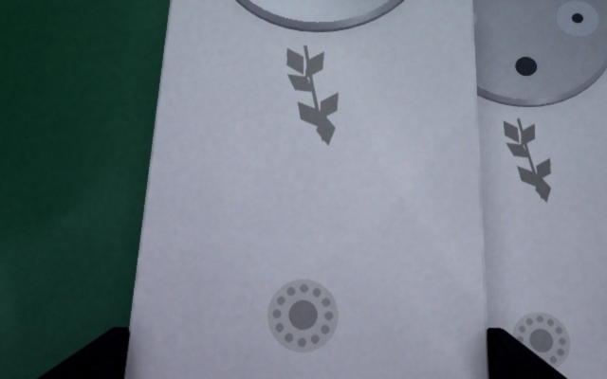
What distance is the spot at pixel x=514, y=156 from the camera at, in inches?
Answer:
Approx. 6.2 inches.
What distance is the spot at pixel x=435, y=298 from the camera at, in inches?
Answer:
Approx. 4.4 inches.
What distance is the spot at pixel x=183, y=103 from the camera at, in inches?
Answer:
Approx. 5.0 inches.
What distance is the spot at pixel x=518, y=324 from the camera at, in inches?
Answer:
Approx. 5.7 inches.
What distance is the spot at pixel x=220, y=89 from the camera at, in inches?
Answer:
Approx. 5.0 inches.
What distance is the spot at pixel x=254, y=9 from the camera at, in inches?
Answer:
Approx. 5.2 inches.
